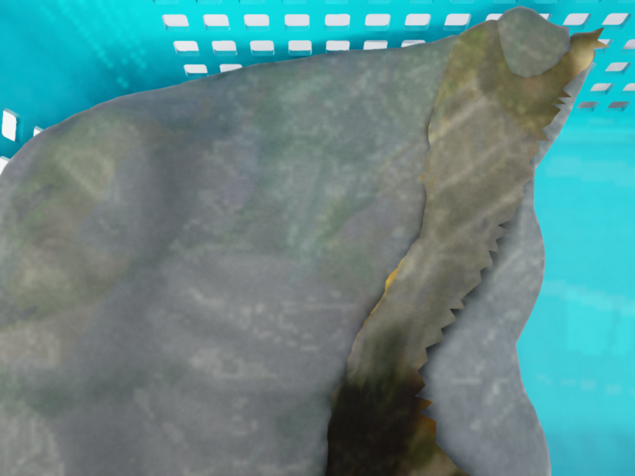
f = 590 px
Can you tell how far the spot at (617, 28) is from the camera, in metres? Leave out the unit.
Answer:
0.193
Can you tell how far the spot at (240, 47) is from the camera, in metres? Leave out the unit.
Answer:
0.198
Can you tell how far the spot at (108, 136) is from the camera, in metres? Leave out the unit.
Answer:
0.143
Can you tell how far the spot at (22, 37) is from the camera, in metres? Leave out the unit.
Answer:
0.161
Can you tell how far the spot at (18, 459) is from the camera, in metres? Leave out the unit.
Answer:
0.111
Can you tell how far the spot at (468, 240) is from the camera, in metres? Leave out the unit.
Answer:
0.137
